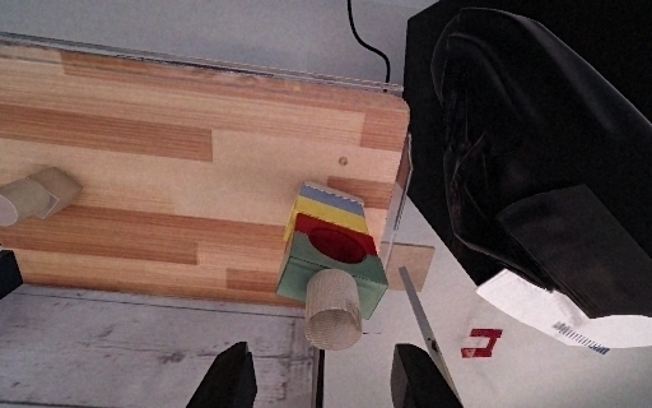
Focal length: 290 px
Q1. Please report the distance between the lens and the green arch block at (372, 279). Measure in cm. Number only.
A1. 16.6

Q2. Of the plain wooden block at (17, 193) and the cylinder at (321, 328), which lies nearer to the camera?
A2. cylinder

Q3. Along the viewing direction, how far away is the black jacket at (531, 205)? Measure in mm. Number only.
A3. 301

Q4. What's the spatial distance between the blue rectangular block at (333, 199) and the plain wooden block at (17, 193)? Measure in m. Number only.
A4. 0.248

